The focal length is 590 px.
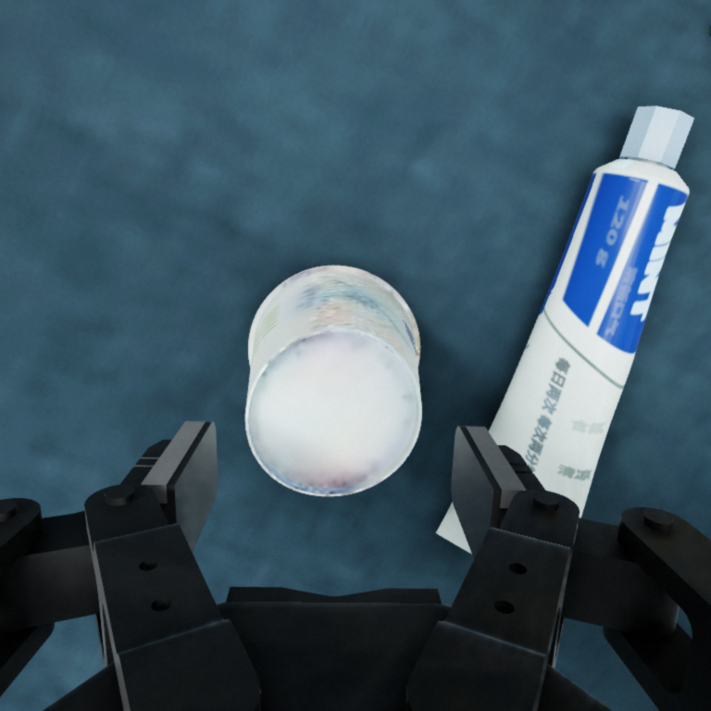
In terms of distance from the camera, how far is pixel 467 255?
0.250 m

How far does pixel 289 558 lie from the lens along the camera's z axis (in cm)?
28.4

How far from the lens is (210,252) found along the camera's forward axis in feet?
0.807

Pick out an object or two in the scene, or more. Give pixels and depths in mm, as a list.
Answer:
- white paper cup (362,422): 181 mm

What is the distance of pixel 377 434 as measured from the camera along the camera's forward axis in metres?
0.182

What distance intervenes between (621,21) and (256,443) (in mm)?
210

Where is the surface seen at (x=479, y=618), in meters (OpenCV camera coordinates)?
(0.015, 0.032, 0.072)

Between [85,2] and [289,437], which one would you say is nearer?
[289,437]

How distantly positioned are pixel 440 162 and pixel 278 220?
7.0 centimetres

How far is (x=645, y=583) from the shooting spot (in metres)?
0.102

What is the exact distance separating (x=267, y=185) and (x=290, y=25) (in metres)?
0.060

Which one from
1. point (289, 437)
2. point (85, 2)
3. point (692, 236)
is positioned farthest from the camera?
point (692, 236)

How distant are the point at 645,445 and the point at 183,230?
0.748ft

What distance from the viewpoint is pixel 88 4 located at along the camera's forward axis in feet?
0.726

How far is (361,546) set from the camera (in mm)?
284

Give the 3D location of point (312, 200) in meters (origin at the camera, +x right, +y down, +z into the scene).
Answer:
(-0.018, -0.063, 0.242)

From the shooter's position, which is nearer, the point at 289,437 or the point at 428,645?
the point at 428,645

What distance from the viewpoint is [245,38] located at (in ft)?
0.741
